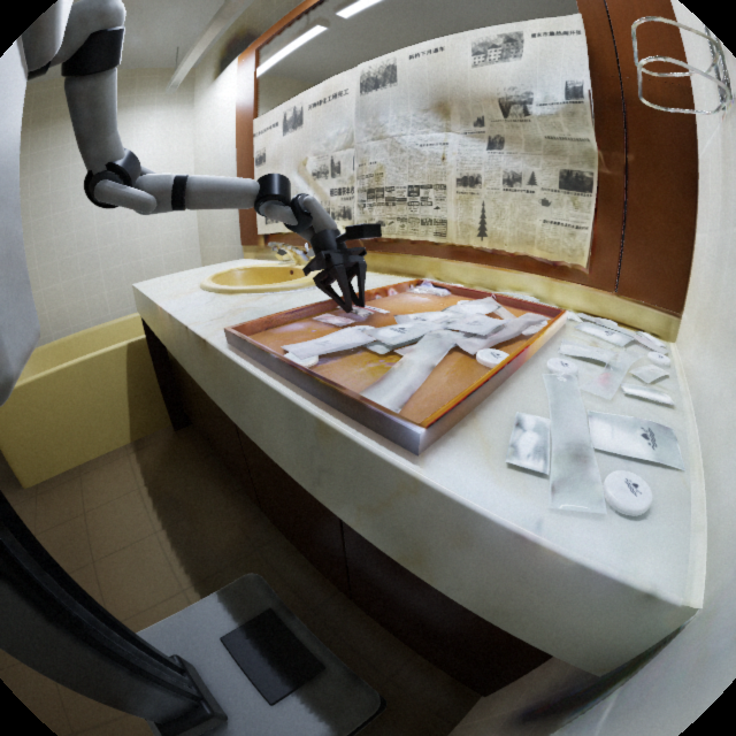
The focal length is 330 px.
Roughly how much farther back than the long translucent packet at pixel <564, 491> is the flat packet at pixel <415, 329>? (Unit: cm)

26.0 cm

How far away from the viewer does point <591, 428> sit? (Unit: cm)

25.2 cm

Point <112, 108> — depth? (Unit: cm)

25.7 cm

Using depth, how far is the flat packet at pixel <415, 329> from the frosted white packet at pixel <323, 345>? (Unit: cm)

12.9 cm

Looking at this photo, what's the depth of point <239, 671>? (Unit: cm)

44.9 cm

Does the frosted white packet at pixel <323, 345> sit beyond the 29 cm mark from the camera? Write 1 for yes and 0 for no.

1

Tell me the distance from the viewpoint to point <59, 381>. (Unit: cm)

108.4 cm

